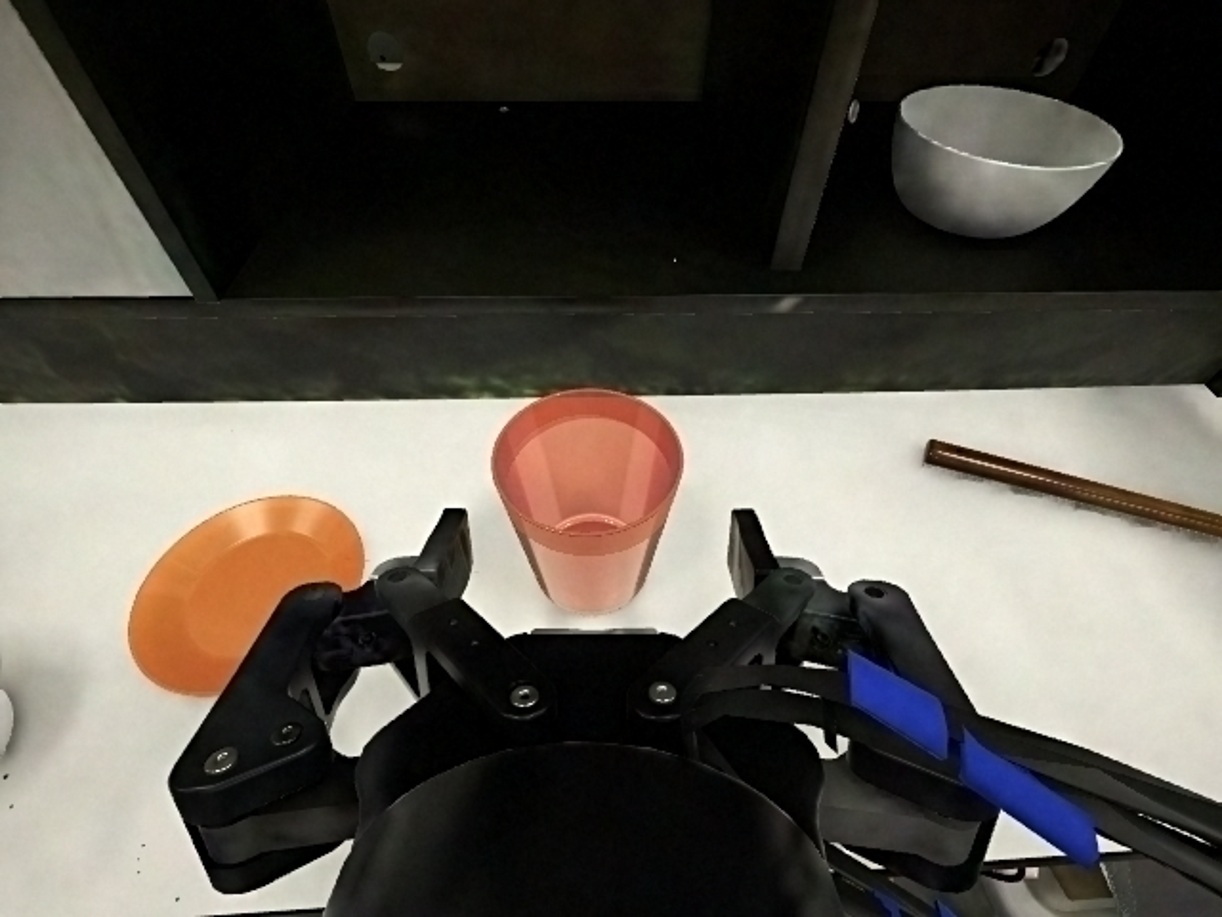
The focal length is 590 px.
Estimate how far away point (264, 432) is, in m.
0.35
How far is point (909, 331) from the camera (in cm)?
34.0
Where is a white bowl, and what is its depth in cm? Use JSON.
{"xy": [969, 167], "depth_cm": 30.4}
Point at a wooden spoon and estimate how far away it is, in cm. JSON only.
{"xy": [982, 463], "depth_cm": 32.4}
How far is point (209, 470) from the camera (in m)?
0.33
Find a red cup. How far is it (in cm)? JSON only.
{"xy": [589, 507], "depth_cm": 30.5}
